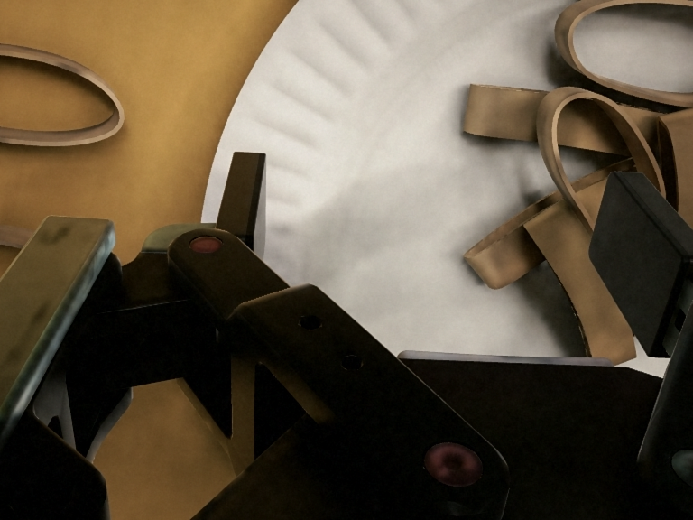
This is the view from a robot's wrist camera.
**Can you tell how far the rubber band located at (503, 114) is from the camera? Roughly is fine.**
Looks like 0.20 m.

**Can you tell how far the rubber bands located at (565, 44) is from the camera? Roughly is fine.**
Looks like 0.19 m.

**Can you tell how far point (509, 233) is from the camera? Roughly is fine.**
Looks like 0.21 m.

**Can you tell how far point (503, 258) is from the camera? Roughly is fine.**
Looks like 0.21 m.

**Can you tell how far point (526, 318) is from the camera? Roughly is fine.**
Looks like 0.23 m.

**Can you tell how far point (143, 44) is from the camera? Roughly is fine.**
Looks like 0.20 m.

